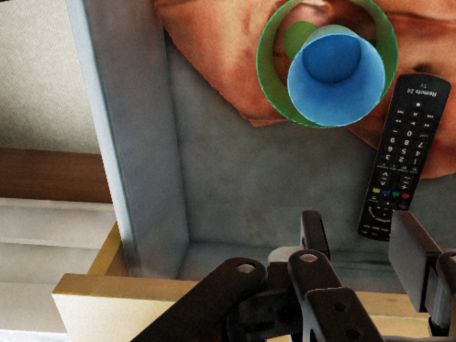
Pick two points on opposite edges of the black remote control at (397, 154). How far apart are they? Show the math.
Real size ≈ 5.0 cm
Opposite edges: (378, 149), (424, 163)
Size in pixels = √((424 - 378)² + (163 - 149)²) = 48 px
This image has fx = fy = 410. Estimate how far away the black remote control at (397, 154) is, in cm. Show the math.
Depth = focal length × real size / size in pixels = 410 × 5.0 / 48 = 42.7 cm
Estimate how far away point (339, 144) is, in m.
0.469
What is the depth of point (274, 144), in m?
0.477
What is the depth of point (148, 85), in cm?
38.8
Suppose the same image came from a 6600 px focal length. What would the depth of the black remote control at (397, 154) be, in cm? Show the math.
Depth = focal length × real size / size in pixels = 6600 × 5.0 / 48 = 687.5 cm
